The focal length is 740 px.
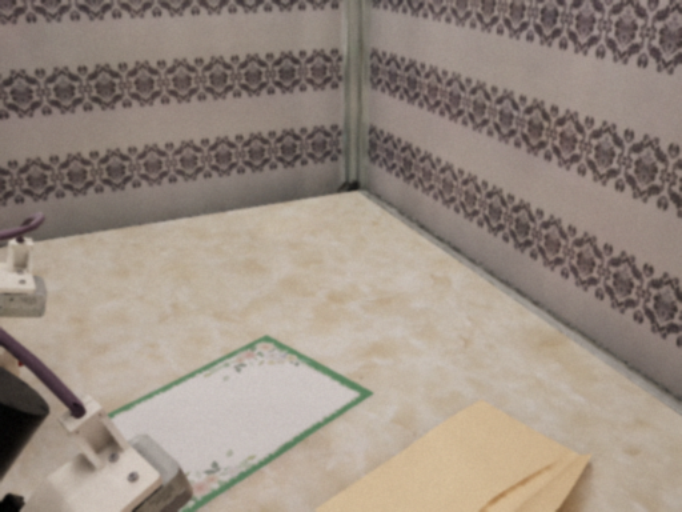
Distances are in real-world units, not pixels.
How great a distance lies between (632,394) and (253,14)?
81.3cm

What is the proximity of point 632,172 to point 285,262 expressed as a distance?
18.49 inches

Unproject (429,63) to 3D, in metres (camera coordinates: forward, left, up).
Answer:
(1.108, -0.133, 0.289)

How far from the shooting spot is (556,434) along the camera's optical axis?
2.273 feet

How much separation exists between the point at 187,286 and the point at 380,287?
25.3 cm

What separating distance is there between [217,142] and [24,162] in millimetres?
303

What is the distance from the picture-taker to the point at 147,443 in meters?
0.393

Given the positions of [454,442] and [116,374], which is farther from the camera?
[116,374]

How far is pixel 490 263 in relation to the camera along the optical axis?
105.0cm

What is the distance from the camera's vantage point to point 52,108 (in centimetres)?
111.3

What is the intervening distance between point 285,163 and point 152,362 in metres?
0.592

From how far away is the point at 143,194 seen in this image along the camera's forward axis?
4.013 feet

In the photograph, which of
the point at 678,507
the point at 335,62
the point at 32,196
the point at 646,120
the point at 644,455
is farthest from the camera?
the point at 335,62

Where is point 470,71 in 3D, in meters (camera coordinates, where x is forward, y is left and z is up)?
(1.019, -0.179, 0.255)

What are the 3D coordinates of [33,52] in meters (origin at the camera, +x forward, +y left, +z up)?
(1.073, 0.447, 0.296)

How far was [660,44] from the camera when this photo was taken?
0.730m

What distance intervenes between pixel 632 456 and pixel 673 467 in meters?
0.034

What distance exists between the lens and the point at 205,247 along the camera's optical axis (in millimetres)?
1078

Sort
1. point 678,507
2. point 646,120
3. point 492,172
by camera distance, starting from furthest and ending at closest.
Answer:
point 492,172 → point 646,120 → point 678,507

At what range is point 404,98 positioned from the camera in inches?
46.90

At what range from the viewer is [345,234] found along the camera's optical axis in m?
1.125

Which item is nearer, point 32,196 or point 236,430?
point 236,430

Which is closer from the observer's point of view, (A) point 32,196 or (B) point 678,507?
(B) point 678,507
